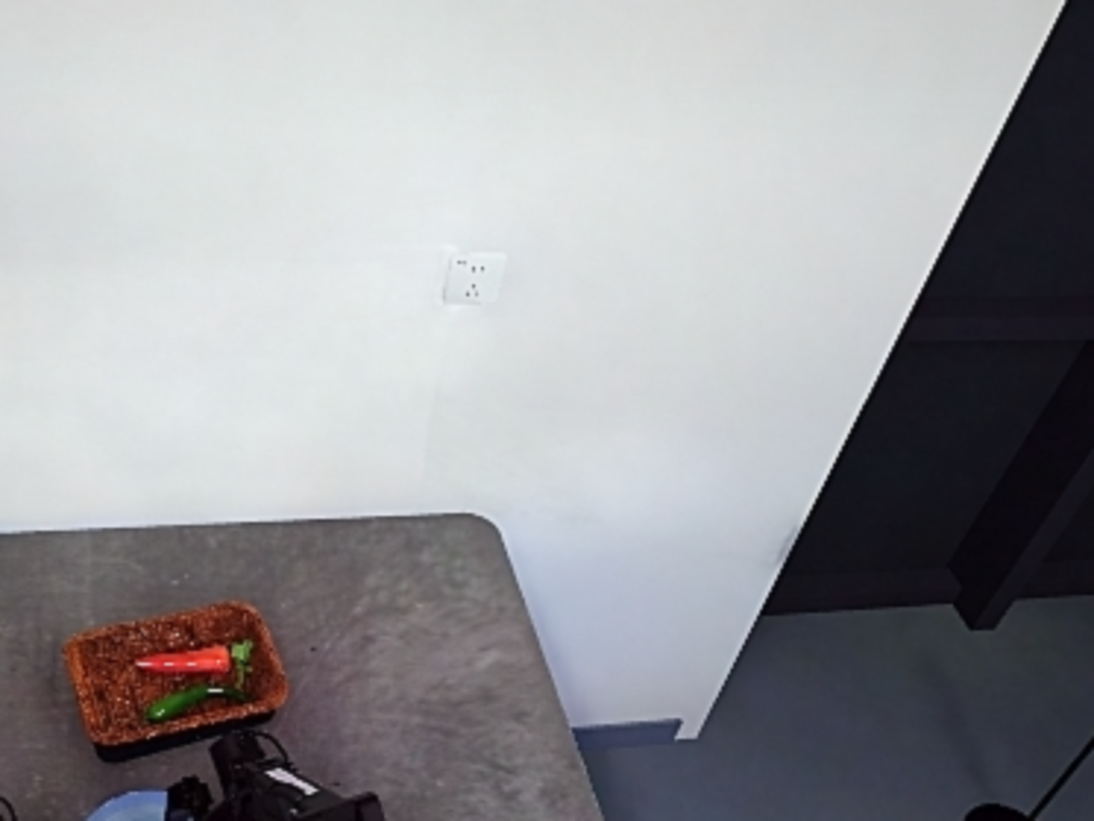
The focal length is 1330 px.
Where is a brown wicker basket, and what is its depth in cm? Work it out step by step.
Position in the image: (89, 652)
Endpoints: (76, 693), (275, 649)
Size in pixels = √((275 - 76)² + (693 - 649)²) = 204 px
Actual size ≈ 28.9 cm
Distance from the camera = focal length × actual size / size in pixels = 1330 × 28.9 / 204 = 188.4 cm
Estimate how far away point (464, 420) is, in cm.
215.7
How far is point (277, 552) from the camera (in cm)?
218.1
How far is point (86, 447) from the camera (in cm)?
204.5
